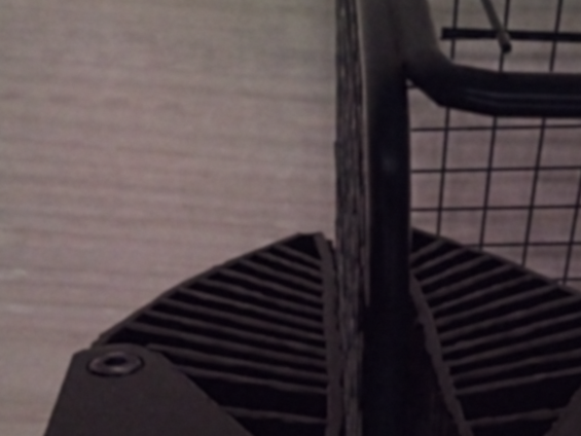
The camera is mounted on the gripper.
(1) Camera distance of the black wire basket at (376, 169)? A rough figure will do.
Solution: 9 cm
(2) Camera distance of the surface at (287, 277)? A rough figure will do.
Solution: 12 cm
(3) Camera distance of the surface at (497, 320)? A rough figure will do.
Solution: 11 cm
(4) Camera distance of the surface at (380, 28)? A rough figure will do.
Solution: 10 cm
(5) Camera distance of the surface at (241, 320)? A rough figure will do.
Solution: 11 cm
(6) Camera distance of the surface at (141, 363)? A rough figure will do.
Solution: 10 cm
